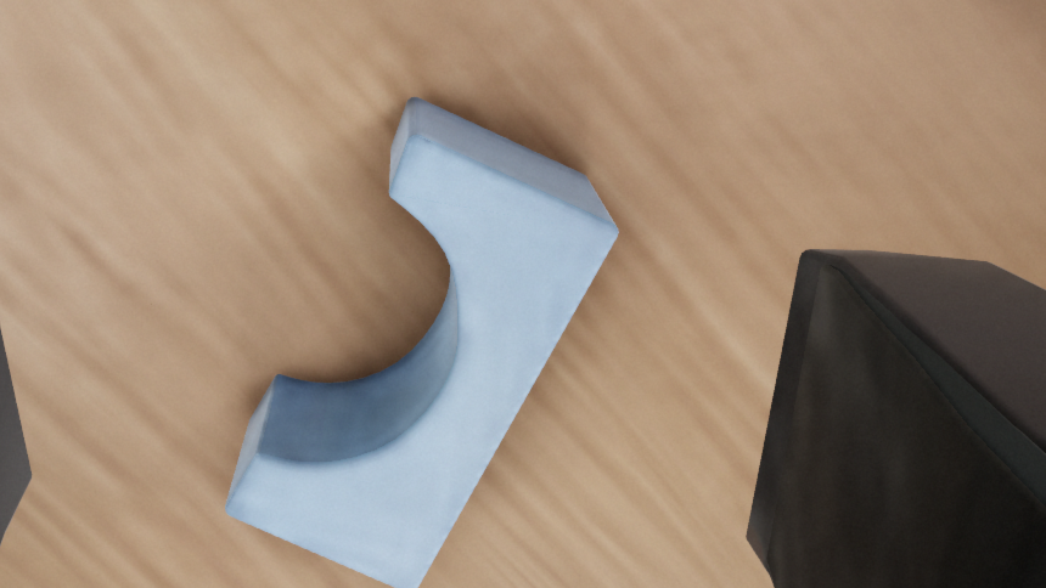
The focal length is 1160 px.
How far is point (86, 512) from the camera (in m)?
0.20
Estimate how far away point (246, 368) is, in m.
0.19
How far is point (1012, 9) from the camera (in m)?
0.18
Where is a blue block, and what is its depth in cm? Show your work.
Pixel: (375, 491)
Opposite edges: (321, 555), (523, 145)
Apparent size = √((523 - 321)² + (555 - 145)²) = 457 px
Actual size ≈ 6.6 cm
Depth = focal length × actual size / apparent size = 1160 × 6.6 / 457 = 16.8 cm
